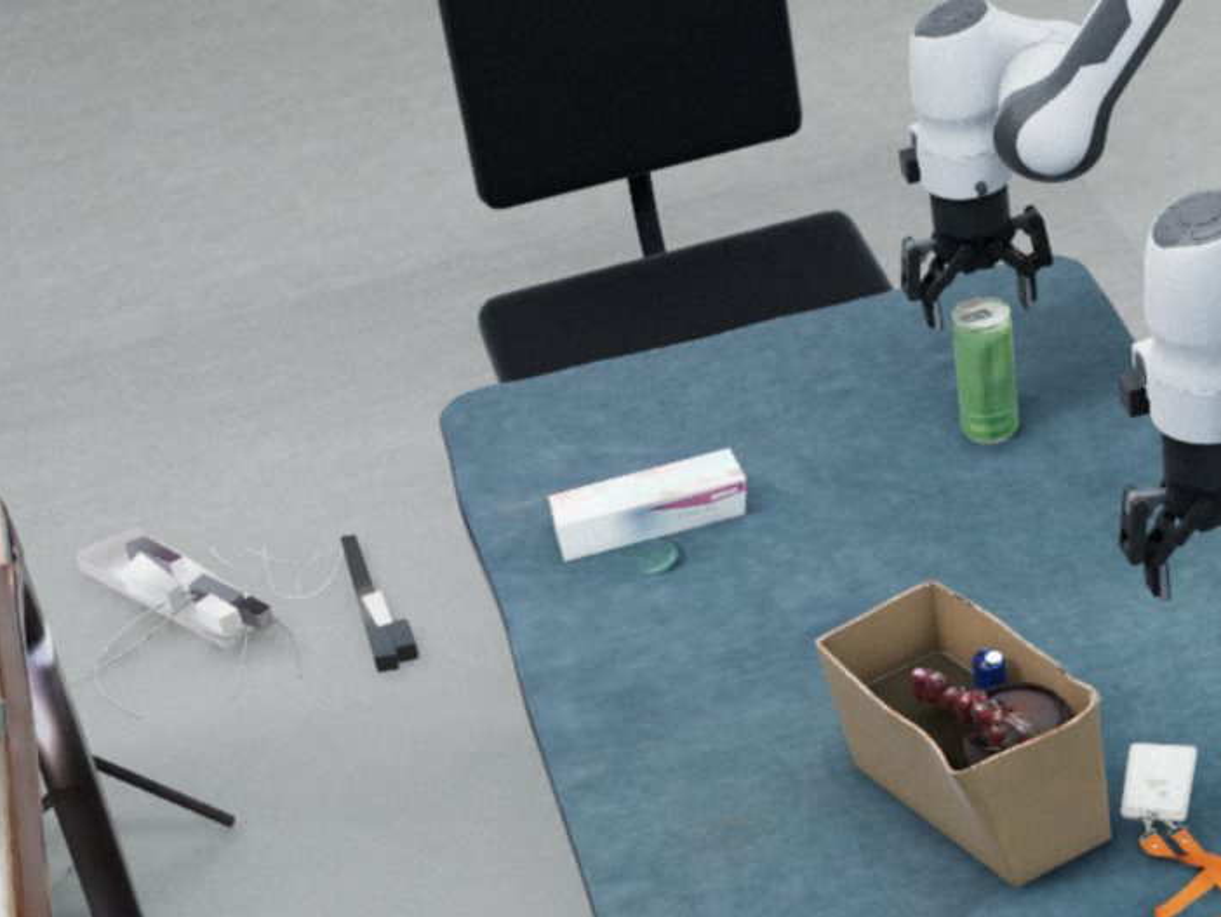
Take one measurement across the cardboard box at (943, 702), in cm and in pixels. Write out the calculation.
Real size ≈ 28.7 cm
Endpoints: (842, 625), (1109, 830)
Size in the image = sqrt((1109 - 842)^2 + (830 - 625)^2) = 337 px
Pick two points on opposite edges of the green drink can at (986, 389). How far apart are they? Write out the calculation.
Real size ≈ 15.0 cm
Endpoints: (980, 297), (990, 443)
Size in the image = sqrt((990 - 980)^2 + (443 - 297)^2) = 146 px
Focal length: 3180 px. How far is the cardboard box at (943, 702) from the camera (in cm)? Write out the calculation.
Distance from the camera = focal length * real size / size in the image = 3180 * 28.7 / 337 = 270.8 cm
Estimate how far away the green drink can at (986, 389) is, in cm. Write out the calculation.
Distance from the camera = focal length * real size / size in the image = 3180 * 15.0 / 146 = 326.7 cm
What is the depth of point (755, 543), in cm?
314.6
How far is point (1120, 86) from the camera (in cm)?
285.0
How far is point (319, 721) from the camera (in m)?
4.255
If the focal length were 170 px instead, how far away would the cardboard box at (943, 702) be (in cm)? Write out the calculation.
Distance from the camera = focal length * real size / size in the image = 170 * 28.7 / 337 = 14.5 cm
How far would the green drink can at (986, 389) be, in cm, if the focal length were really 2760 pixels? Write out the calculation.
Distance from the camera = focal length * real size / size in the image = 2760 * 15.0 / 146 = 283.6 cm
